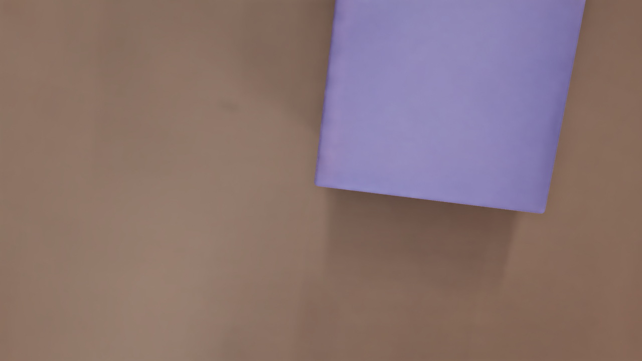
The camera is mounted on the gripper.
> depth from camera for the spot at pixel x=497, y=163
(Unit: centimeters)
19.5 cm
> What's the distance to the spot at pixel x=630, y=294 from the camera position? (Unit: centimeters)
26.6 cm
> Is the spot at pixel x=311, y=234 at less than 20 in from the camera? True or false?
true
